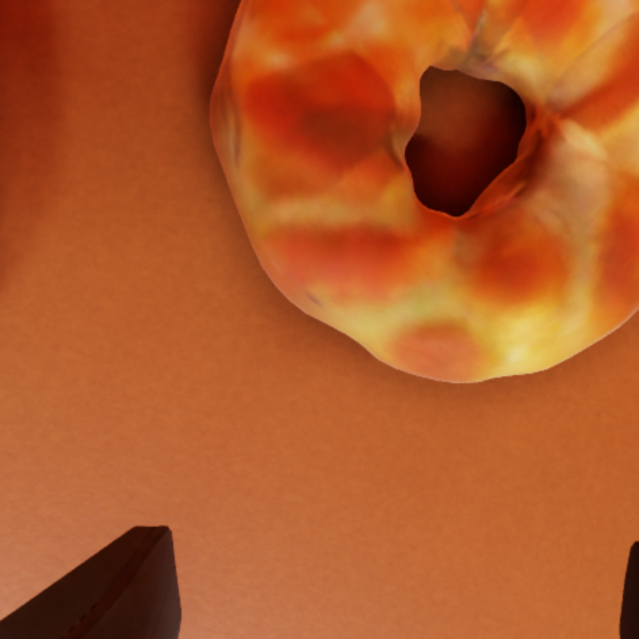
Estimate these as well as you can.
In the image from the wrist camera, what shift lines the gripper up on the curved bread located at column 321, row 104? A rough figure will do. Answer in a sentence. Answer: To center the curved bread located at column 321, row 104 on the tool axis, the gripper moves 0.02m left and 0.04m up.
In the image from the wrist camera, what shift lines the gripper up on the spot at column 252, row 117? A rough figure will do. Answer in a sentence. Answer: To center the spot at column 252, row 117 on the tool axis, the gripper moves 0.03m left and 0.03m up.
In the image from the wrist camera, what shift lines the gripper up on the spot at column 38, row 240? A rough figure will do. Answer in a sentence. Answer: To center the spot at column 38, row 240 on the tool axis, the gripper moves 0.07m left and 0.01m up.
how far do the fingers have to go forward to get to the curved bread located at column 321, row 104
A rough figure will do. Answer in a sentence. Answer: The approach depth from the fingertips to the curved bread located at column 321, row 104 is about 0.08m.
How far past the fingertips, in the pointing direction, is the spot at column 38, row 240? A rough figure will do. Answer in a sentence. Answer: The approach-axis offset between the TCP and the spot at column 38, row 240 is 0.08m.
Along the approach axis only, how far from the fingertips to the spot at column 252, row 117? A rough figure will do. Answer in a sentence. Answer: The forward distance from the fingertips along the gripper's axis to the spot at column 252, row 117 is 0.08m.
